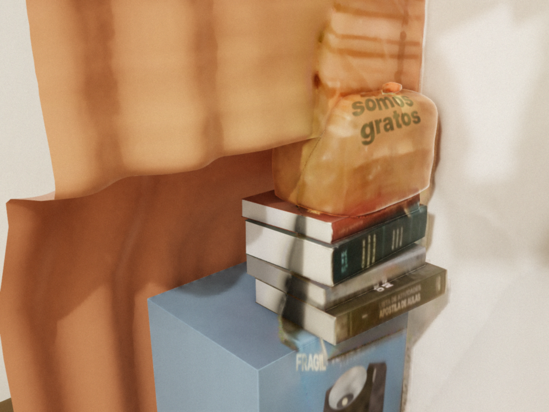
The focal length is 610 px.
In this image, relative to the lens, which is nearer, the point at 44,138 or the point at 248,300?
the point at 248,300

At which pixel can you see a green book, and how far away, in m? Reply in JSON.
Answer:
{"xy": [368, 244], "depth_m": 0.871}

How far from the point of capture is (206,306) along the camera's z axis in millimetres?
933

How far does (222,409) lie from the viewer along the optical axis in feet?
2.831

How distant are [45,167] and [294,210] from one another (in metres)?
0.572

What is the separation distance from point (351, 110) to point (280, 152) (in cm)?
13.3

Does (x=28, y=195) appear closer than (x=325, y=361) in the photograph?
No

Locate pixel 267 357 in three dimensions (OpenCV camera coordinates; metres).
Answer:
(-0.009, 0.200, 0.801)

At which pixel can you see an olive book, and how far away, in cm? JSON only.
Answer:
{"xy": [402, 289], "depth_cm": 89.0}

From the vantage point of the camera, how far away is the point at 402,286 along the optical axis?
899 millimetres

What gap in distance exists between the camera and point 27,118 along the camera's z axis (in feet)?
3.722

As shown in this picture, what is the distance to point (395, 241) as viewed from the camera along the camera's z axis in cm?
92.3

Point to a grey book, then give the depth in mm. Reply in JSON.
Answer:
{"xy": [268, 274], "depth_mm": 906}

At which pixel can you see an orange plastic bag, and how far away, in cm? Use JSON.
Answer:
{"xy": [369, 150], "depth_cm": 82.0}

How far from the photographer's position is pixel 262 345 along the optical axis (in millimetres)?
828

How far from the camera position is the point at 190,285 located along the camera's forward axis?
3.289ft

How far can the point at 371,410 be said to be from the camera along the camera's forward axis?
98.8 centimetres

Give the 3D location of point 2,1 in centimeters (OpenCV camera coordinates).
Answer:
(-47.4, -35.6, 105.7)

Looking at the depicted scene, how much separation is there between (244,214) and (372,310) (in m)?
0.240

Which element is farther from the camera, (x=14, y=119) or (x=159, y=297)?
(x=14, y=119)

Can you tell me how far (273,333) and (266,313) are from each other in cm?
5.7
